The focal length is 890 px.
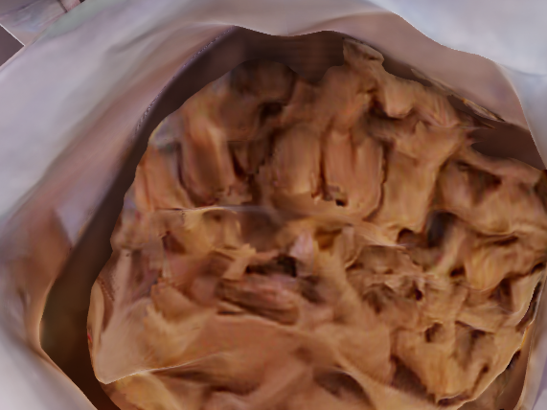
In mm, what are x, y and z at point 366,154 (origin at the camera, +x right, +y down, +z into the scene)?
(49, -26, 463)

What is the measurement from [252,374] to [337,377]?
0.042 meters

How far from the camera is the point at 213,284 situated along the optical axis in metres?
0.480

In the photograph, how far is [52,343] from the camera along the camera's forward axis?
1.534 feet

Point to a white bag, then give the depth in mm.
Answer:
(387, 301), 466 mm

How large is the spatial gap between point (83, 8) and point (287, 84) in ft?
0.430

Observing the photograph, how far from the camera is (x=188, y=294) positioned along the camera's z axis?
0.473 meters

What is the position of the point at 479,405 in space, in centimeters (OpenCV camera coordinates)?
(11.6, 11.4, 49.4)

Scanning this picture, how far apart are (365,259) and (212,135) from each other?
0.103 metres

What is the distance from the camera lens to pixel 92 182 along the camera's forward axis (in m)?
0.463

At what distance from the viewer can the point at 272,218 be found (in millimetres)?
456

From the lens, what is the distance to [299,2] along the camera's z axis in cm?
37.2

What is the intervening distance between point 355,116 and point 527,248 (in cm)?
11.4

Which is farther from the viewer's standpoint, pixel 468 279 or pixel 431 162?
pixel 431 162

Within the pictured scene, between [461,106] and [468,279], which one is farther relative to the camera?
[461,106]

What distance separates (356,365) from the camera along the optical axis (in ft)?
1.387

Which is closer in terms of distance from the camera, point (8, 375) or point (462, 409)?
point (8, 375)

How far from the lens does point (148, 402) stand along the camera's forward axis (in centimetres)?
47.5
